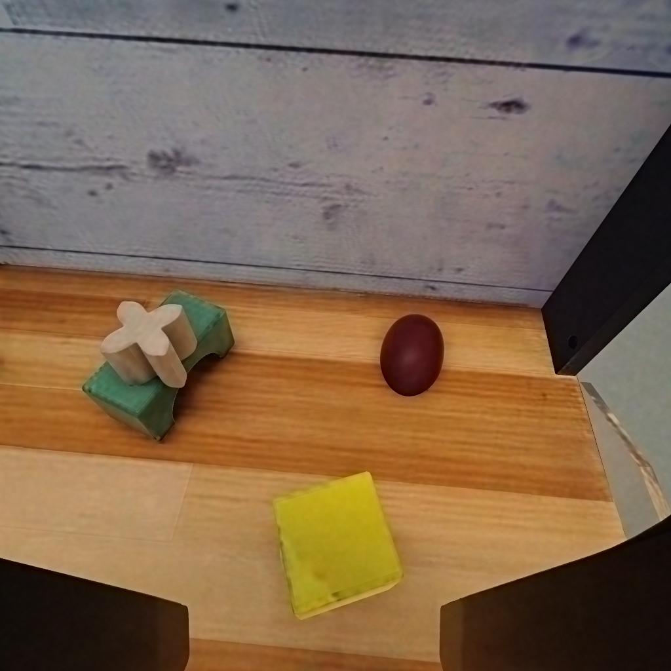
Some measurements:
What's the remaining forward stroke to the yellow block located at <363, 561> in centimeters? 2.0 cm.
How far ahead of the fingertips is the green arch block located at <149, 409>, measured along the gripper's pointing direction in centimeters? 8.1 cm.
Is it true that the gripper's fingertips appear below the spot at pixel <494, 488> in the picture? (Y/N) Y.
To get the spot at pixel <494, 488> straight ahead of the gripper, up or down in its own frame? Down.
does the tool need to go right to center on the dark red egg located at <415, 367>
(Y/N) Y.
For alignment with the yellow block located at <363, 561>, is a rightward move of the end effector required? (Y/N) Y.
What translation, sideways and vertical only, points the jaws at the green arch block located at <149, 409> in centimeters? 7.1 cm to the left, 2.5 cm up.
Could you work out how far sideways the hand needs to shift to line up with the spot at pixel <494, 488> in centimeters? 7.3 cm to the right.
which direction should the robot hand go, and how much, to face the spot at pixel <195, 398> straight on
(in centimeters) 6.3 cm to the left, 2.2 cm up.
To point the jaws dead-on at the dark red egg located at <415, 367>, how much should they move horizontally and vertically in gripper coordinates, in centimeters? 4.3 cm to the right, 3.7 cm up.
